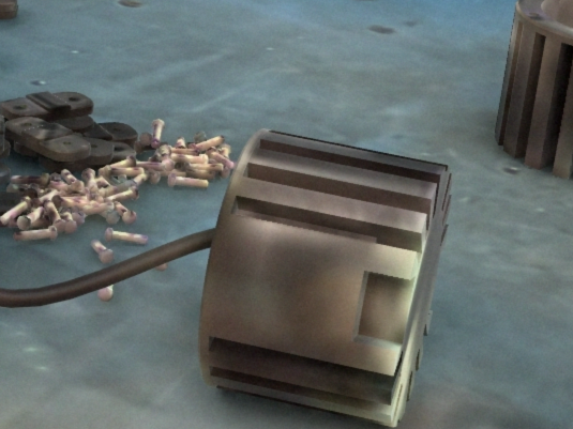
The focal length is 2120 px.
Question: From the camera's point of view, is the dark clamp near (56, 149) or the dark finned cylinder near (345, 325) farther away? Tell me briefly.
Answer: The dark clamp is the farther one.

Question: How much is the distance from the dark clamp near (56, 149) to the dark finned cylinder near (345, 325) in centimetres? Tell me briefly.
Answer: The distance is about 13.7 centimetres.

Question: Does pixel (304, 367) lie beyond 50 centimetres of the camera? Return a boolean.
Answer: false

